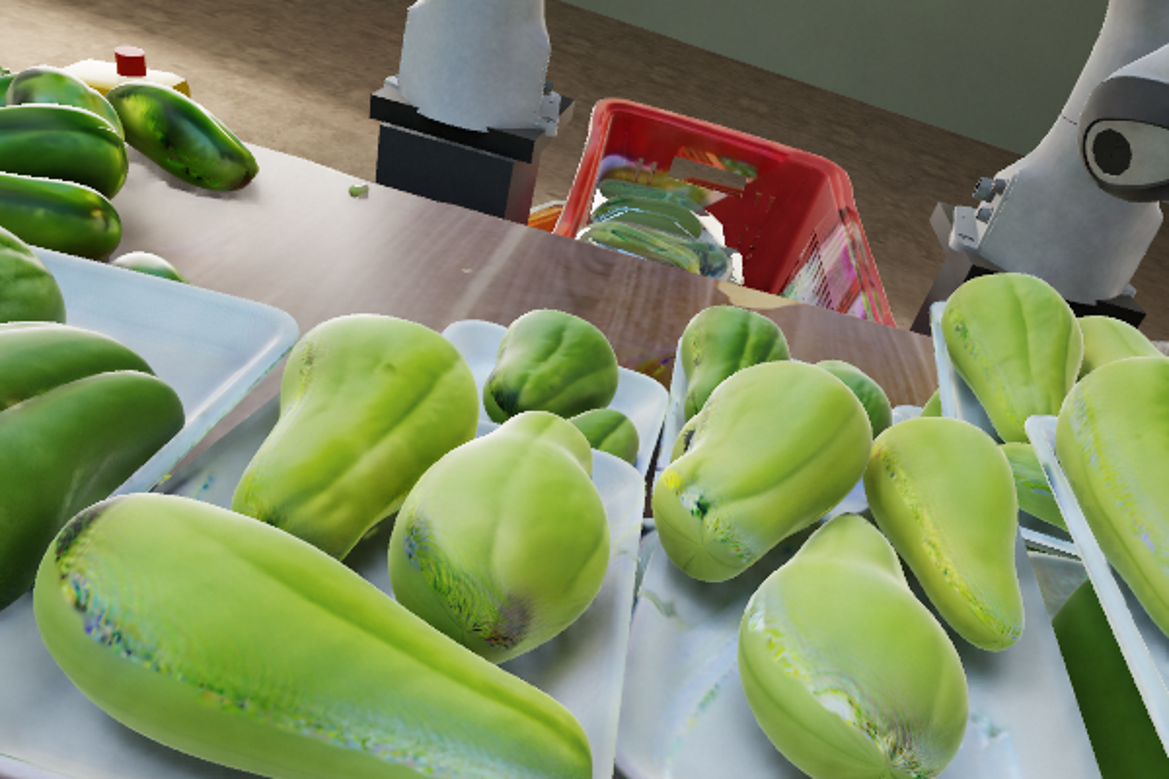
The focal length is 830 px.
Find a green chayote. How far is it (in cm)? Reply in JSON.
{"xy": [846, 602], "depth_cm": 21.8}
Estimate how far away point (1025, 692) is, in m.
0.261
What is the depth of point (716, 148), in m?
1.141
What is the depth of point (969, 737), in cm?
25.2
